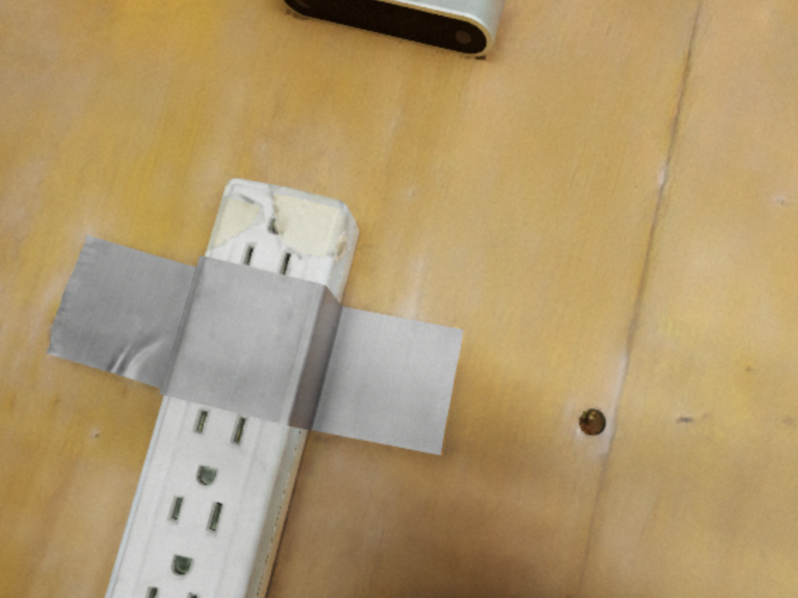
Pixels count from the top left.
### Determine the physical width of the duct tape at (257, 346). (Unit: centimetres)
about 4.7 cm

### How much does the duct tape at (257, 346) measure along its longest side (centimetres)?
about 15.1 cm

